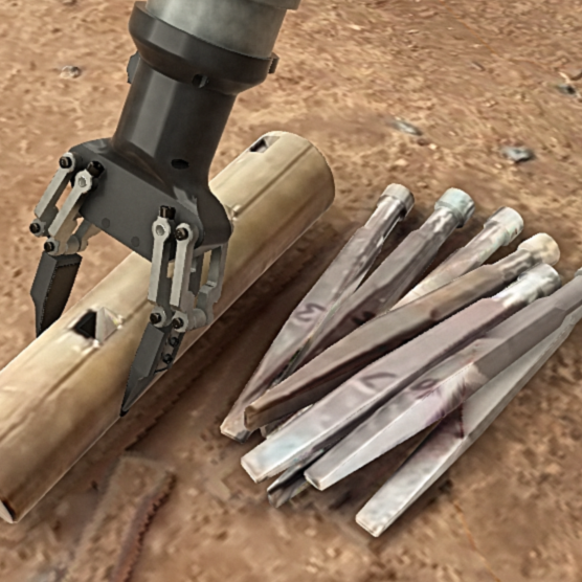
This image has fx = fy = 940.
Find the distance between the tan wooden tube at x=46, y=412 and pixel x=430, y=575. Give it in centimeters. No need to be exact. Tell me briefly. Straight line: 20 centimeters.
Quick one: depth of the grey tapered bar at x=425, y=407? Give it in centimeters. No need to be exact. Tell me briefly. I'd estimate 48 centimeters.
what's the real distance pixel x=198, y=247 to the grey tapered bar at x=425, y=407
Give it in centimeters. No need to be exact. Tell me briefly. I get 14 centimeters.
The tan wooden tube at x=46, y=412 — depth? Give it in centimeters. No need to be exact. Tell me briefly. It's roughly 46 centimeters from the lens.
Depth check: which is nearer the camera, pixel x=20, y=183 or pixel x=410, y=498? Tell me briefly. It looks like pixel x=410, y=498 is nearer.
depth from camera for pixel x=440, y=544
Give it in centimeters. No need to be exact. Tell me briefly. Depth: 47 centimeters.
